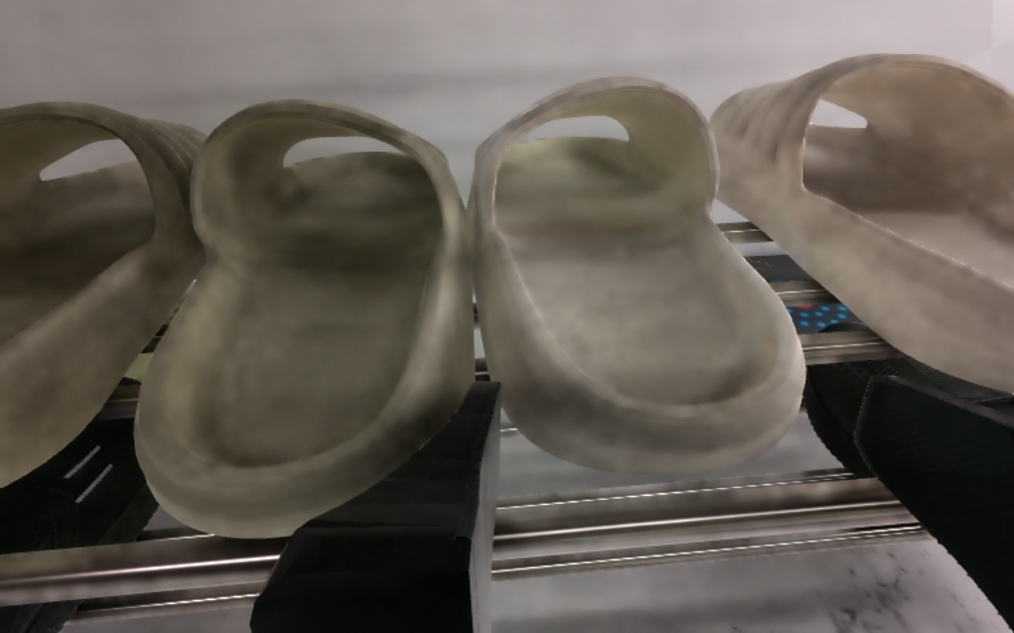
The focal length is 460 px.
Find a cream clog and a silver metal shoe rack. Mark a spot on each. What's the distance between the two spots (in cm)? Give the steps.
Cream clog: pixel (643, 384), depth ≈ 12.8 cm
Silver metal shoe rack: pixel (578, 534), depth ≈ 11.4 cm
Offset in the image plane ≈ 4.0 cm
Depth offset = 12.8 - 11.4 = 1.4 cm
Straight-line distance = sqrt(offset in the image plane^2 + depth offset^2) = sqrt(4.0^2 + 1.4^2) = 4.2 cm
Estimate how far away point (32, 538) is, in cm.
20.9
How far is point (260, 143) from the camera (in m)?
0.200
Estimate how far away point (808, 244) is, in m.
0.195
